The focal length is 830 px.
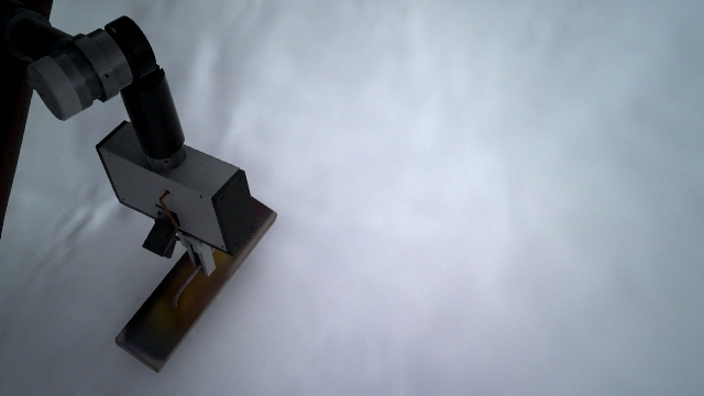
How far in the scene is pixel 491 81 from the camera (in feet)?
3.884

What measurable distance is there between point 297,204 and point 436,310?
8.64 inches

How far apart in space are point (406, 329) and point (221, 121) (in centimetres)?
36.2

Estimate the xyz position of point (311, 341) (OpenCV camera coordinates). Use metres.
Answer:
(-0.047, 0.169, 0.976)

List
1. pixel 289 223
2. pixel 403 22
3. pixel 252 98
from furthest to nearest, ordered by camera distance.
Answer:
pixel 403 22, pixel 252 98, pixel 289 223

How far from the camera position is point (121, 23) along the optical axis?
677 millimetres

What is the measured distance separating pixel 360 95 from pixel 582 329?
0.425 m

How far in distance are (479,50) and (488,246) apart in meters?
0.312

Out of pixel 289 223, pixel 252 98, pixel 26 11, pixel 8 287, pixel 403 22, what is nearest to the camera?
pixel 26 11

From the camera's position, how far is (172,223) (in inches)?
32.58

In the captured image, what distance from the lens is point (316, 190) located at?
1.065 meters

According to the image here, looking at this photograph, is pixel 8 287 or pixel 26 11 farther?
pixel 8 287

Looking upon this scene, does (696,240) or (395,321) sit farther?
(696,240)

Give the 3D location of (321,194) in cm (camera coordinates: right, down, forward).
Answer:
(-3.9, -0.5, 106.4)

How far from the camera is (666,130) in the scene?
119.2 cm

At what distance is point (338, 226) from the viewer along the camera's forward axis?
41.20 inches

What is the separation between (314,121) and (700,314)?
0.561 m

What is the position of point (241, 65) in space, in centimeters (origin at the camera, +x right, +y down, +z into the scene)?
(-15.1, -18.1, 113.2)

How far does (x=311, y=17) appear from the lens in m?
1.189

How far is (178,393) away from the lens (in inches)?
36.49

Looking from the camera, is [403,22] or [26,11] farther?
[403,22]

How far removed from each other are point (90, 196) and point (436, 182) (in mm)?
439

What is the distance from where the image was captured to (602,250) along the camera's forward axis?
3.575ft
